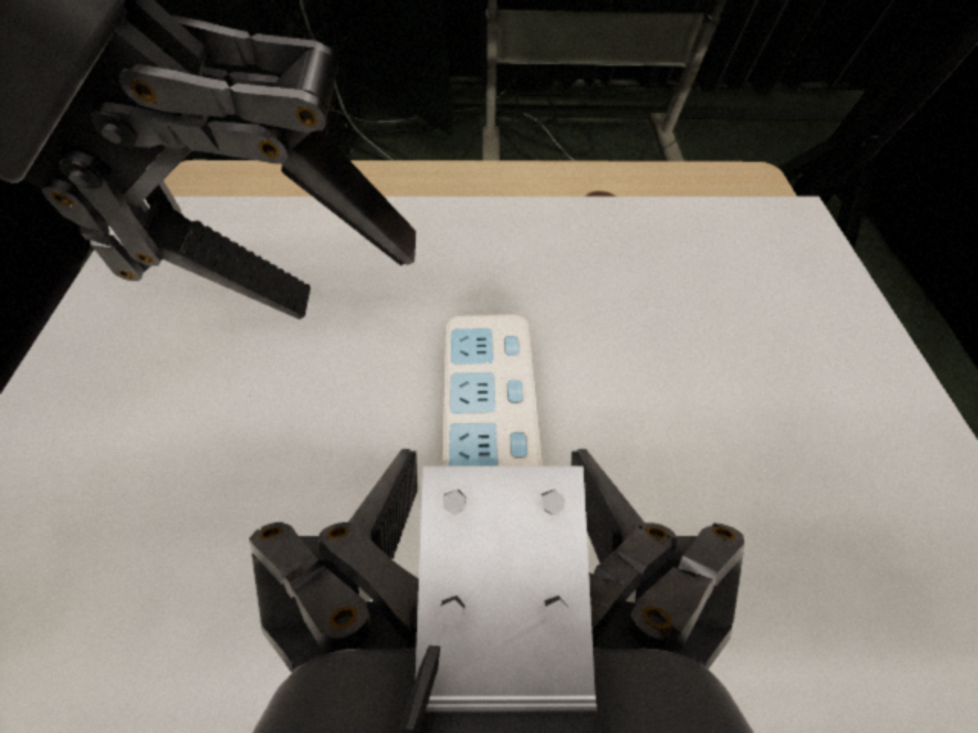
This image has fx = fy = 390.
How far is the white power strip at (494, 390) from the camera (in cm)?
29.8
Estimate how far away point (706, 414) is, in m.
0.317
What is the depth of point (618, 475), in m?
0.292
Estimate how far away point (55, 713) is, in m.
0.223
